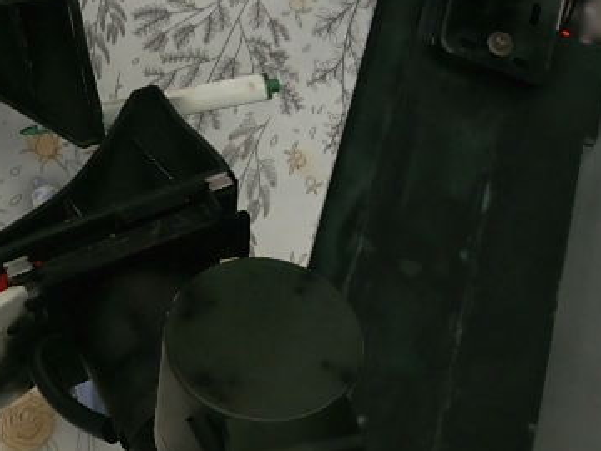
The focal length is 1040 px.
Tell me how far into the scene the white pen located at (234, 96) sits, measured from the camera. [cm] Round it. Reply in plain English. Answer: Measured from the camera, the white pen located at (234, 96) is 47 centimeters away.
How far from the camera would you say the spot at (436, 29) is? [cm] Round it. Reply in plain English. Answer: The camera sees the spot at (436, 29) at a depth of 64 centimeters.
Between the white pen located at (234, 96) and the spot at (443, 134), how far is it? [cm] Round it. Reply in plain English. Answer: Measured point to point, the spot at (443, 134) and the white pen located at (234, 96) are 17 centimeters apart.
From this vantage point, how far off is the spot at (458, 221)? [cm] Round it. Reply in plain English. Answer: Seen from the camera, the spot at (458, 221) lies at a depth of 59 centimeters.
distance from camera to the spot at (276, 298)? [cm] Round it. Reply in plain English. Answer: The depth of the spot at (276, 298) is 30 centimeters.
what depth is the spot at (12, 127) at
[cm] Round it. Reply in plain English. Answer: From where the picture was taken, the spot at (12, 127) is about 54 centimeters away.
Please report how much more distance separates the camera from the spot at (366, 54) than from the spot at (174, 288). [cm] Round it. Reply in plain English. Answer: Seen from the camera, the spot at (366, 54) lies further off than the spot at (174, 288) by about 24 centimeters.
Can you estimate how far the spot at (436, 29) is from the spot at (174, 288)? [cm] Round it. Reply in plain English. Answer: The 3D distance between the spot at (174, 288) and the spot at (436, 29) comes to 32 centimeters.
